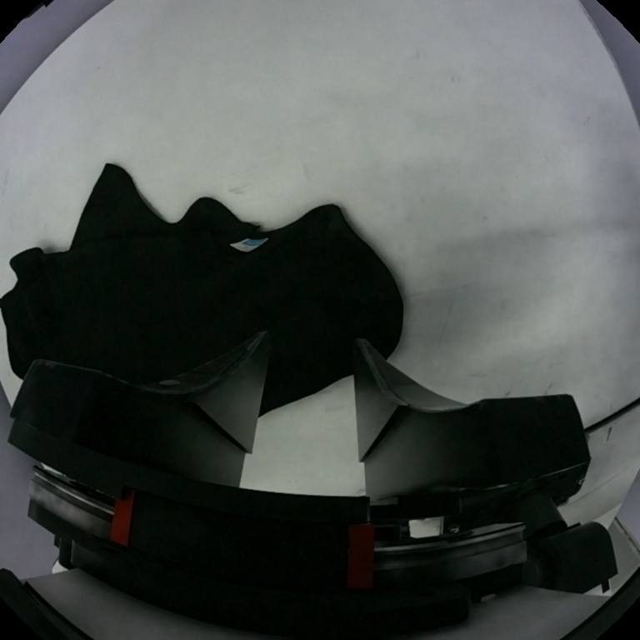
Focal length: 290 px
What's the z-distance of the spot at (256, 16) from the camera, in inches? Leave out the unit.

6.4

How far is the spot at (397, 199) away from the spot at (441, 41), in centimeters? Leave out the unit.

16.9

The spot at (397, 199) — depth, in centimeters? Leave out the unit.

20.1

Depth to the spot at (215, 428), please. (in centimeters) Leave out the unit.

8.2

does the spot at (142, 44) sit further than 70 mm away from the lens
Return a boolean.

True

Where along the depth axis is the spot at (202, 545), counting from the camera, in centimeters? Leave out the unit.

2.4

